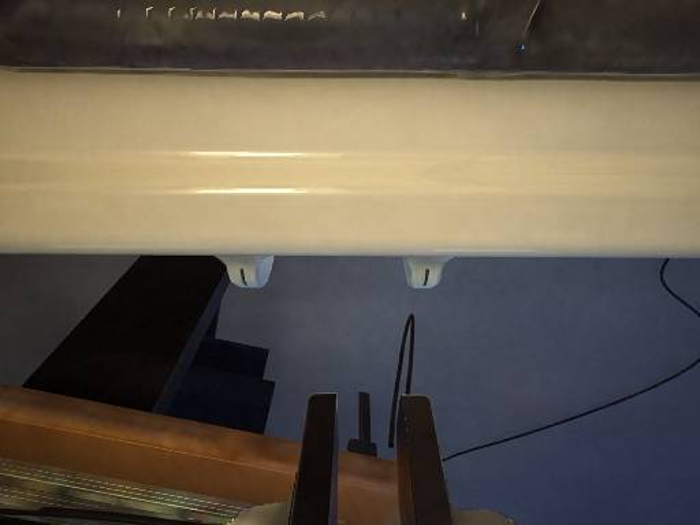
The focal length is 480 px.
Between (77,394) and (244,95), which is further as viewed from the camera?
(77,394)

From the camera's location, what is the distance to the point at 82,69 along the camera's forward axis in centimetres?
11.5

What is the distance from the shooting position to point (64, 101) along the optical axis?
0.388 feet

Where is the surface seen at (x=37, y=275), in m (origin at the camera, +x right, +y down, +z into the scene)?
(-0.769, 0.032, 1.186)

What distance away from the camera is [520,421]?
1396 millimetres

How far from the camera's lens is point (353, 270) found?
1.17 m

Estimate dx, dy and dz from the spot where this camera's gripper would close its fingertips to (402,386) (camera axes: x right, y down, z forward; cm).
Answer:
(14.3, 30.6, 122.4)

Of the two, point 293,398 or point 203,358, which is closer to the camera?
point 203,358

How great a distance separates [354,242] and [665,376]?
4.929ft

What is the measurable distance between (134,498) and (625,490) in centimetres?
163.1

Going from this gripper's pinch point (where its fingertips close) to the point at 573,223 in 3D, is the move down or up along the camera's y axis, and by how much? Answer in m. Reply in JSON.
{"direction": "up", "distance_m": 0.048}

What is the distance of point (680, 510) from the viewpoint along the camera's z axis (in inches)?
61.71

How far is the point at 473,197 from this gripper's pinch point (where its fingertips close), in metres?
0.06

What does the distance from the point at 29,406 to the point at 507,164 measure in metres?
0.42

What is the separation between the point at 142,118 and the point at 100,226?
30 mm

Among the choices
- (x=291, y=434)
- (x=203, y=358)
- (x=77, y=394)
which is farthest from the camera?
(x=291, y=434)

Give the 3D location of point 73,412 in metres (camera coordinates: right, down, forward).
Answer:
(-0.223, 0.121, 0.389)

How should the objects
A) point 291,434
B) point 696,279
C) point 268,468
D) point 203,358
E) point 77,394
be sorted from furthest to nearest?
point 291,434 → point 696,279 → point 203,358 → point 77,394 → point 268,468

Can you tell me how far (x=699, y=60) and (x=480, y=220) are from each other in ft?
0.19

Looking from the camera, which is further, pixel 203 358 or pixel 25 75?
pixel 203 358

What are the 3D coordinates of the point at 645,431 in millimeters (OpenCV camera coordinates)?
(866, 494, 1410)

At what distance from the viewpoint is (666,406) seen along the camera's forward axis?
136.6 cm

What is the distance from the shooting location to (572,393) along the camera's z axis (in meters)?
1.35

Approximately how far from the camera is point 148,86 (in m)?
0.12

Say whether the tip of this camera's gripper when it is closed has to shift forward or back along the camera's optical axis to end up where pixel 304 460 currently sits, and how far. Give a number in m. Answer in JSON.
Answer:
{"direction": "back", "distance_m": 0.022}

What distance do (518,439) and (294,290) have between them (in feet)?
2.68

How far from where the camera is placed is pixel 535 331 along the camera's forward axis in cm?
125.3
